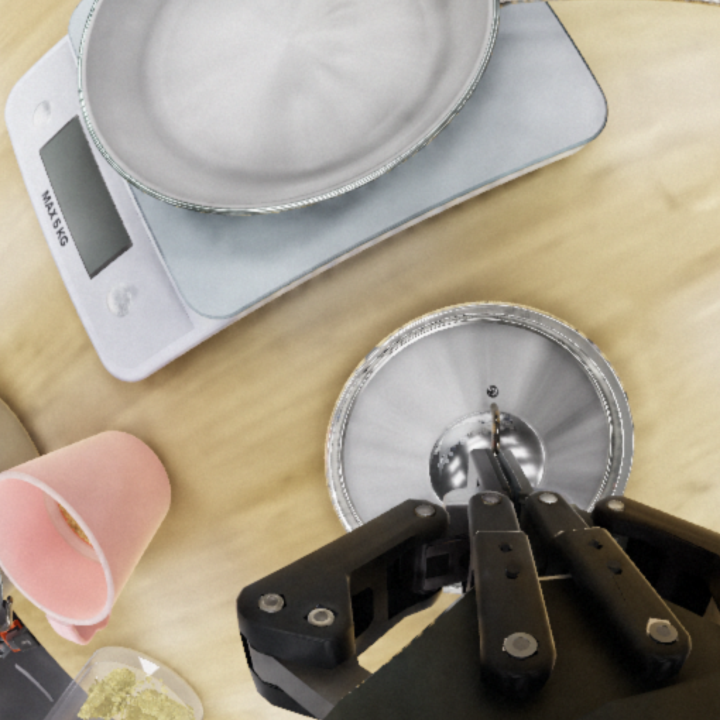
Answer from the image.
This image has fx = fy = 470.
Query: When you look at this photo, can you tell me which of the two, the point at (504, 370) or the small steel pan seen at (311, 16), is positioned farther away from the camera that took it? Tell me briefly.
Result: The point at (504, 370) is further away.
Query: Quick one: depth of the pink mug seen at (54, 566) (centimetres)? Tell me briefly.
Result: Close to 15.4cm.
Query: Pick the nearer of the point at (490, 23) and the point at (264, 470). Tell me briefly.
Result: Closer: the point at (490, 23)
